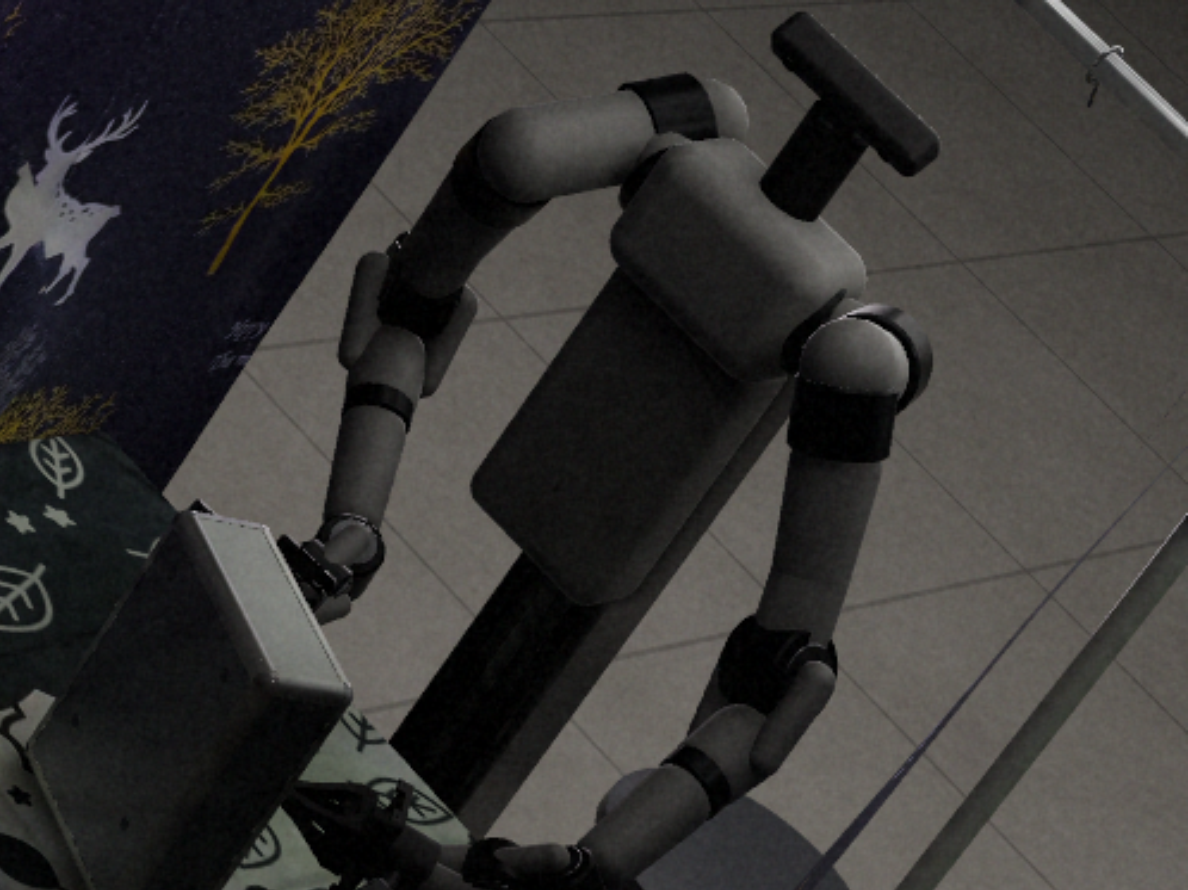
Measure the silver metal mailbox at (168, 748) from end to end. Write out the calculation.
True size ≈ 30.7 cm
Endpoints: (83, 878), (288, 570)
Apparent size = √((288 − 83)² + (878 − 570)²) = 370 px
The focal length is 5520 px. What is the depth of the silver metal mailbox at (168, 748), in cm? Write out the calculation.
Distance = focal length × true size ÷ apparent size = 5520 × 30.7 ÷ 370 = 458.0 cm
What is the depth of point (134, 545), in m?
5.023
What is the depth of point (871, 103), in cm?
468.5
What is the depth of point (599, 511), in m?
4.891
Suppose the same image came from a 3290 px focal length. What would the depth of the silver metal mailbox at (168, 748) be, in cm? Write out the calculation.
Distance = focal length × true size ÷ apparent size = 3290 × 30.7 ÷ 370 = 273.0 cm
